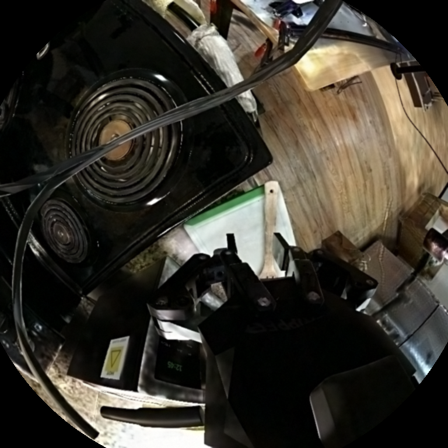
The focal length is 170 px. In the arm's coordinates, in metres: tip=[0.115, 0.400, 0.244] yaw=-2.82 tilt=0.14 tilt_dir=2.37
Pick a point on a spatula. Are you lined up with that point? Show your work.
Spatula: pixel (269, 207)
Where the gripper would land: (231, 193)
Gap right in the image: about 0.071 m
Gap up in the image: about -0.024 m
Image right, in the arm's axes = (cos(yaw), sin(yaw)) = (cos(-2.82), sin(-2.82)) = (-0.949, -0.316)
Image up, in the arm's axes = (-sin(yaw), cos(yaw)) = (0.316, -0.949)
Move = gap right * image right + gap up * image up = 0.071 * (-0.949, -0.316) + (-0.024) * (0.316, -0.949) = (-0.075, 0.000) m
Goal = tip + move = (0.115, 0.400) + (-0.075, 0.000) = (0.040, 0.400) m
Distance to move = sqrt((-0.075)^2 + 0.000^2) = 0.075 m
Lined up (within 0.02 m)? 0.075 >= 0.02, so no
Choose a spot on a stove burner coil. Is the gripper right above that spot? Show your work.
Stove burner coil: pixel (126, 149)
Where the gripper would land: (231, 193)
Gap right in the image: about -0.159 m
Gap up in the image: about 0.095 m
Image right, in the arm's axes = (cos(yaw), sin(yaw)) = (cos(-2.82), sin(-2.82)) = (-0.949, -0.316)
Image up, in the arm's axes = (-sin(yaw), cos(yaw)) = (0.316, -0.949)
Move = gap right * image right + gap up * image up = -0.159 * (-0.949, -0.316) + 0.095 * (0.316, -0.949) = (0.181, -0.040) m
Goal = tip + move = (0.115, 0.400) + (0.181, -0.040) = (0.296, 0.360) m
Distance to move = sqrt(0.181^2 + (-0.040)^2) = 0.185 m
Lined up (within 0.02 m)? 0.185 >= 0.02, so no
